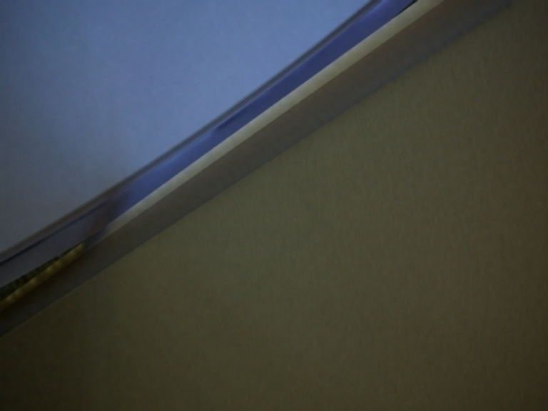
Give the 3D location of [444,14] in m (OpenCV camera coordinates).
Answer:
(0.032, -0.036, 0.364)

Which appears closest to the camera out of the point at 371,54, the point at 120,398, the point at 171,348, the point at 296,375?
the point at 371,54

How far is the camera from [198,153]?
0.575 metres

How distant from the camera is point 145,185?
0.570m

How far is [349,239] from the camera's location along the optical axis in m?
0.426

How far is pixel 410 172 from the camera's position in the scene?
0.394 m

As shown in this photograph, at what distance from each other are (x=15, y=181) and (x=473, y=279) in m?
0.215

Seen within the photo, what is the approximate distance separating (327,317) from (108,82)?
0.151m

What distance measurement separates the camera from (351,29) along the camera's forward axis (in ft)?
1.875

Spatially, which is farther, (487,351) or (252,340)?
(252,340)

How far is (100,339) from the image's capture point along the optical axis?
59.0 cm

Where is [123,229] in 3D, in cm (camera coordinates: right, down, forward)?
(-4.2, 0.7, 54.4)

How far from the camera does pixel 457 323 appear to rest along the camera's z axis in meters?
0.391

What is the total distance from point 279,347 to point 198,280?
0.045 m

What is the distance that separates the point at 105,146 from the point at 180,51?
0.036 metres

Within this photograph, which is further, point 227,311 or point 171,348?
point 171,348

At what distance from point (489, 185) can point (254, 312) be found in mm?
126

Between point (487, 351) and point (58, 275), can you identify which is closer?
point (487, 351)

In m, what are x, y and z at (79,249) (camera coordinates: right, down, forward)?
(-0.059, 0.013, 0.587)

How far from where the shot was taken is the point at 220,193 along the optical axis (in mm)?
482

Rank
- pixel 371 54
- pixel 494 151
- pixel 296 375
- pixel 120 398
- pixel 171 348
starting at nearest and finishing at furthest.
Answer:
pixel 494 151 < pixel 371 54 < pixel 296 375 < pixel 171 348 < pixel 120 398

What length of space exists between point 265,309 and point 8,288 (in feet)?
2.728

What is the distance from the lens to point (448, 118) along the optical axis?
0.376 m
